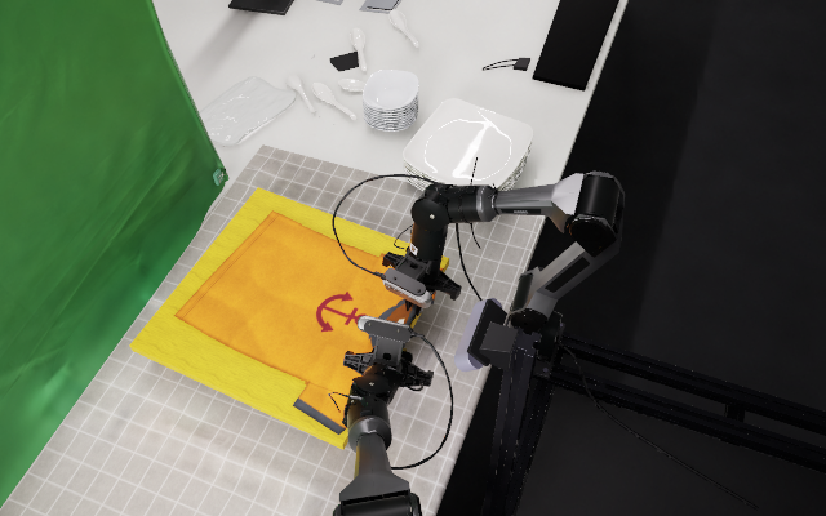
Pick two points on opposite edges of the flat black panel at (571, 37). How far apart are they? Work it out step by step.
Physical span: about 14.5 cm
Edges: (548, 29), (600, 49)
Apparent span = sqrt((600 - 548)^2 + (49 - 29)^2) = 56 px
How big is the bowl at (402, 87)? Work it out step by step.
Physical span: about 12.4 cm
Edges: (363, 89), (417, 89)
Apparent span = 417 - 363 = 54 px
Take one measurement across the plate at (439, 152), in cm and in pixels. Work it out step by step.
Physical span: about 23.5 cm
Edges: (419, 129), (517, 165)
Apparent span = sqrt((517 - 419)^2 + (165 - 129)^2) = 104 px
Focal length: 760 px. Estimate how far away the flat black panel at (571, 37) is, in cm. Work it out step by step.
Depth = focal length * physical span / apparent span = 760 * 14.5 / 56 = 196.8 cm
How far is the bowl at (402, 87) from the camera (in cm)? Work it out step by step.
Depth = focal length * physical span / apparent span = 760 * 12.4 / 54 = 174.5 cm
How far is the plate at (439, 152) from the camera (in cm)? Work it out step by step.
Depth = focal length * physical span / apparent span = 760 * 23.5 / 104 = 171.7 cm
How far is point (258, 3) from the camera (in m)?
2.078
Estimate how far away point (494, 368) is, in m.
2.241
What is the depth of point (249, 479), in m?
1.280
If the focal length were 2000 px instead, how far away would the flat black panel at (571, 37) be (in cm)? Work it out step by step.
Depth = focal length * physical span / apparent span = 2000 * 14.5 / 56 = 517.9 cm
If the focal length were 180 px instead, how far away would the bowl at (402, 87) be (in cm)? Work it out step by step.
Depth = focal length * physical span / apparent span = 180 * 12.4 / 54 = 41.3 cm
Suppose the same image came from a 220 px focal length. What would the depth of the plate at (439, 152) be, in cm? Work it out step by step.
Depth = focal length * physical span / apparent span = 220 * 23.5 / 104 = 49.7 cm
